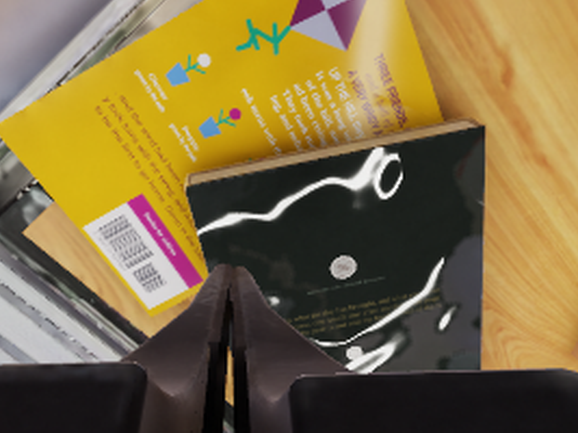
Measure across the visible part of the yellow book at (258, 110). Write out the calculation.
Actual span ≈ 19.3 cm
Edges: (73, 222), (411, 20)
Apparent span = sqrt((411 - 73)^2 + (222 - 20)^2) = 394 px
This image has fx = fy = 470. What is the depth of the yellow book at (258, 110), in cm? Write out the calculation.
Distance = focal length * actual span / apparent span = 470 * 19.3 / 394 = 23.0 cm
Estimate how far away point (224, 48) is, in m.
0.216
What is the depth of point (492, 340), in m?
0.312
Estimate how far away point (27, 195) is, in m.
0.270
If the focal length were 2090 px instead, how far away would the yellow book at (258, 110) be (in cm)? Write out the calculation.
Distance = focal length * actual span / apparent span = 2090 * 19.3 / 394 = 102.4 cm
